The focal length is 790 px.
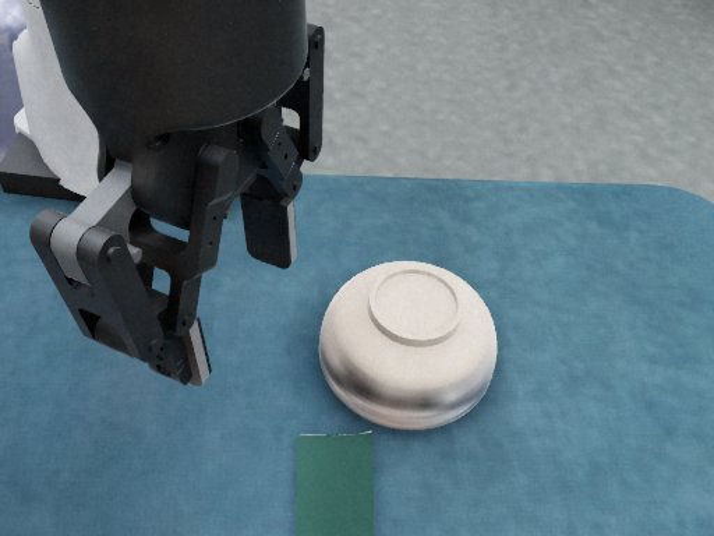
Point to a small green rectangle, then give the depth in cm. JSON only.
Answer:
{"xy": [331, 499], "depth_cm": 45.5}

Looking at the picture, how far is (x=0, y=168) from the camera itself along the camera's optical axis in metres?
0.584

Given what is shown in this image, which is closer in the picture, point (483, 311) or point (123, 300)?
point (123, 300)

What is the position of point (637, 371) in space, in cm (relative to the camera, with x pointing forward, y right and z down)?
(53.0, 18.9, 7.0)

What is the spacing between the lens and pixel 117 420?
18.94 inches

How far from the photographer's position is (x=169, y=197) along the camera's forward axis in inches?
9.53

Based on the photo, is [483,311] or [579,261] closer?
[483,311]

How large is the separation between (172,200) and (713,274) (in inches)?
18.79

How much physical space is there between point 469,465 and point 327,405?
9.5 cm

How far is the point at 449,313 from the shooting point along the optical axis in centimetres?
48.4

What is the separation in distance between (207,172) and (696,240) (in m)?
0.481

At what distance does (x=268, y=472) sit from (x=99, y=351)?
141 mm

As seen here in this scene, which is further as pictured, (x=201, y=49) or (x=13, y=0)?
(x=13, y=0)

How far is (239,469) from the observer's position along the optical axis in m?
0.466

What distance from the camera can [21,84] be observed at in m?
0.571

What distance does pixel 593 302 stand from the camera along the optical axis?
0.567 m

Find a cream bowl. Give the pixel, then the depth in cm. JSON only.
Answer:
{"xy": [399, 311], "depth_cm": 48.2}

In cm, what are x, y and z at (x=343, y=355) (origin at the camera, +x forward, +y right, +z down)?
(48.2, -0.8, 5.3)

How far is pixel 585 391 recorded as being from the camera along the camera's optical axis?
0.517 meters
